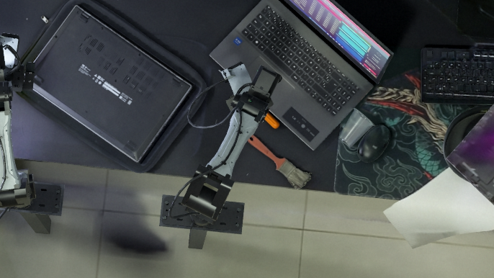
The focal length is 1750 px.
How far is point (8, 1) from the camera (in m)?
4.487
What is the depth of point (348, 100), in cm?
447.1
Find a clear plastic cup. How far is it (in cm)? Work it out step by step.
Pixel: (354, 129)
Opposite edges: (342, 141), (365, 116)
Apparent span = √((365 − 342)² + (141 − 116)²) = 34 px
Actual span ≈ 8.7 cm
Distance = focal length × actual span / apparent span = 1750 × 8.7 / 34 = 447.8 cm
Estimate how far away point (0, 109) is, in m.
3.926
